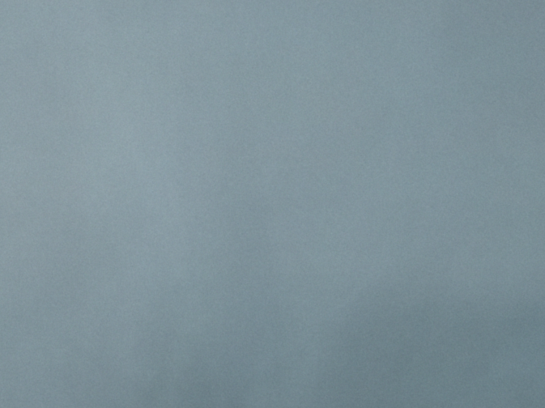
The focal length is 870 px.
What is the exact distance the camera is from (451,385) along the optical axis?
0.305ft

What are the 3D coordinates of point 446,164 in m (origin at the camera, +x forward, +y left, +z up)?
(0.084, -0.017, 0.004)

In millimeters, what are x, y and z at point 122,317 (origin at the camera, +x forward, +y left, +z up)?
(90, 15, -12)

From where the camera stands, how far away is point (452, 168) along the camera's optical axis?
0.084 m

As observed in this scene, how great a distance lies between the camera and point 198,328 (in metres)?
0.090

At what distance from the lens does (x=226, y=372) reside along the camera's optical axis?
3.63 inches

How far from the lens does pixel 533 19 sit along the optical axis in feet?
0.257

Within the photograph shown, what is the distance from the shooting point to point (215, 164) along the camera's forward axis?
0.083 metres

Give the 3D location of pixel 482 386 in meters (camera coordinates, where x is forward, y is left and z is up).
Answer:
(0.093, -0.022, -0.019)

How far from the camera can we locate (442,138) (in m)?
0.083

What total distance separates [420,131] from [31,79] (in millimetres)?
37

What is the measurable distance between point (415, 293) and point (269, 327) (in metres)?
0.015

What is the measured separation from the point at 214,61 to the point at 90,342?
33 mm

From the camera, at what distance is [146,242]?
86 millimetres

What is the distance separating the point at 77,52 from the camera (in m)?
0.079

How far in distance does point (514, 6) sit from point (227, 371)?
0.046 metres

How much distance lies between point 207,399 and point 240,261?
0.017m
